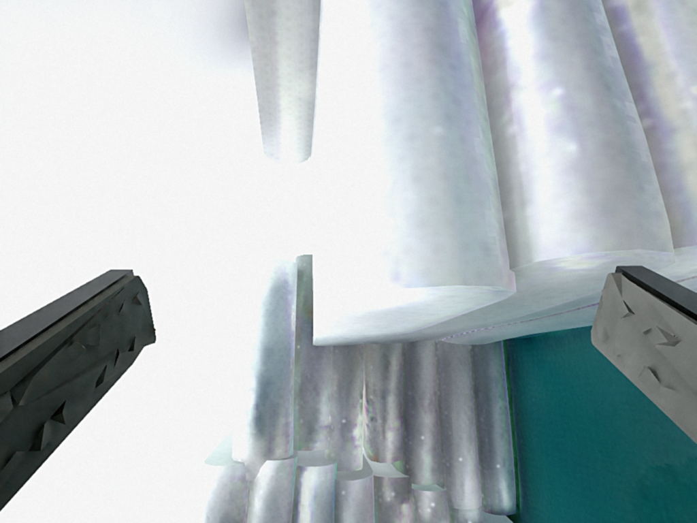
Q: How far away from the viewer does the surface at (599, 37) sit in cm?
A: 10.7 centimetres.
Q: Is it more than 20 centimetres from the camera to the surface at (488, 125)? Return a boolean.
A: False
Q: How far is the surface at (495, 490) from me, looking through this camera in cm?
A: 36.6 centimetres.
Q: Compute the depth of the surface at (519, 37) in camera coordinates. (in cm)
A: 11.2 centimetres.
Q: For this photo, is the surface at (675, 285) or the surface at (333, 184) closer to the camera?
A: The surface at (675, 285).
